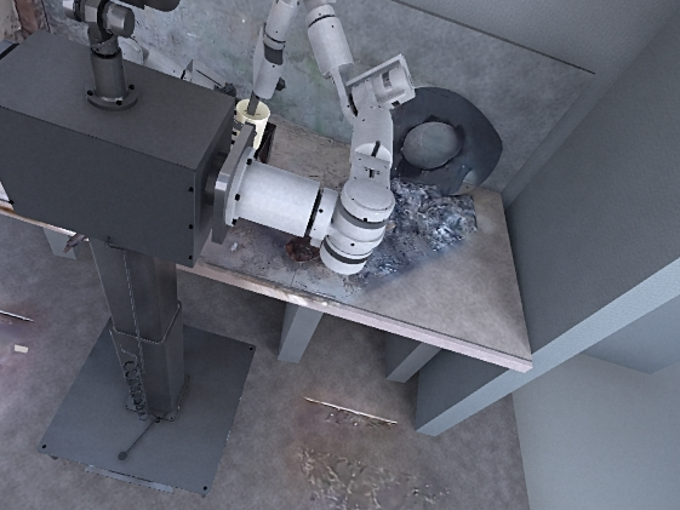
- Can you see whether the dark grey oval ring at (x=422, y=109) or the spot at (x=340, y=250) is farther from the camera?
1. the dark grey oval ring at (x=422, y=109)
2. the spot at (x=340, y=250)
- 1.
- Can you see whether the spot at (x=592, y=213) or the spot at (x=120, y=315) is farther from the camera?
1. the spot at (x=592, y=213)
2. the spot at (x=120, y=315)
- 1.
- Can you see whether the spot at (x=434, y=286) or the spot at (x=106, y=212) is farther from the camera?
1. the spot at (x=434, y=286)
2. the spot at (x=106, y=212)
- 1.
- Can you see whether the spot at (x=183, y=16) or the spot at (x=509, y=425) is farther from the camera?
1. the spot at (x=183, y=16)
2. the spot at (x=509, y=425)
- 2.
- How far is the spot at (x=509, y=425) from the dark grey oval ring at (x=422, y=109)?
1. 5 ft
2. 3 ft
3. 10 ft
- 1.
